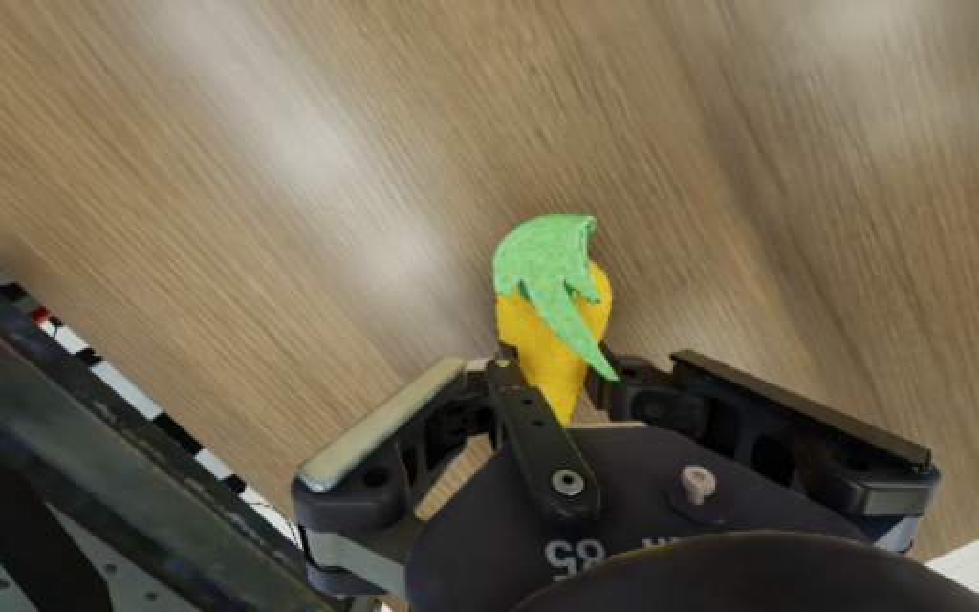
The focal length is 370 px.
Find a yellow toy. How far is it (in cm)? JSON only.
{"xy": [559, 322], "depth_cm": 10.0}
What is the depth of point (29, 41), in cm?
13.7
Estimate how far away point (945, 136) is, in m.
0.156
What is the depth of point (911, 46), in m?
0.146
